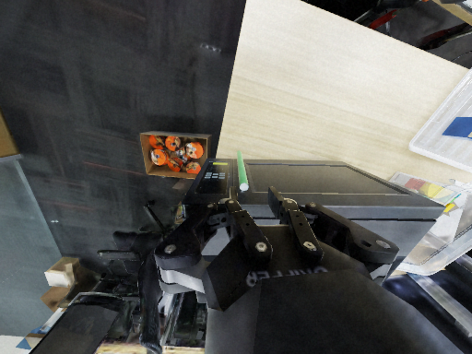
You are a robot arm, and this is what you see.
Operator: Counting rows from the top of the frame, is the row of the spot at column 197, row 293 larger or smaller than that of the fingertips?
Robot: Larger.
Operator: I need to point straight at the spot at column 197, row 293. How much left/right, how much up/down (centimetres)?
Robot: 10.4 cm to the left; 28.0 cm down.
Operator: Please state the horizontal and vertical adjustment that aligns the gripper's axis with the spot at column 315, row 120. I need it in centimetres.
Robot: 22.7 cm to the right; 10.7 cm up.
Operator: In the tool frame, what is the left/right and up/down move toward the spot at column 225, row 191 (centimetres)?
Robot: 3.5 cm to the left; 3.0 cm down.
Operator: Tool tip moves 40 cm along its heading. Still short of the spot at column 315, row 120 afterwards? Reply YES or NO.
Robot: NO.
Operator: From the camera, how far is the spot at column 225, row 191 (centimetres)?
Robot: 25.1 cm.
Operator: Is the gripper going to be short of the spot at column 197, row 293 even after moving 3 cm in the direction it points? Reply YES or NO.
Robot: YES.
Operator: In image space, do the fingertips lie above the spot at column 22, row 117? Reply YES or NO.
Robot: NO.
